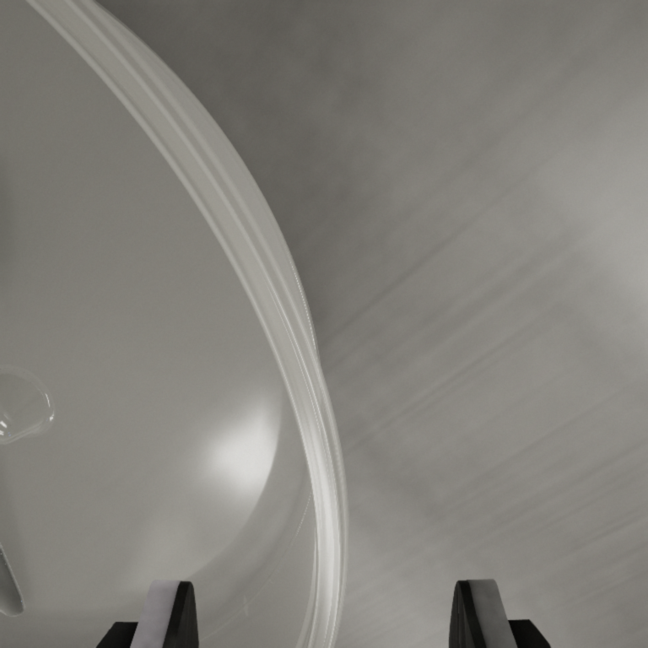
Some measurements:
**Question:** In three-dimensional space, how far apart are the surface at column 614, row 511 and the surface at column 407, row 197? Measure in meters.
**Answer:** 0.101 meters or so.

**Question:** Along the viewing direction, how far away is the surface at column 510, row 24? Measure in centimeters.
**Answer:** That's 13.7 centimeters.

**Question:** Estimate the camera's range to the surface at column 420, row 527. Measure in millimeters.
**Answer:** Looks like 192 millimeters.

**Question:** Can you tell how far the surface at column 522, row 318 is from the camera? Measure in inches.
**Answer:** The surface at column 522, row 318 sits about 6.3 inches away.

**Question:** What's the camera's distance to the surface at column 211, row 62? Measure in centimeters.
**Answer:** It's roughly 15.1 centimeters from the lens.

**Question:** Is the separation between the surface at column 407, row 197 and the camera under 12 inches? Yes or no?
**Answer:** Yes

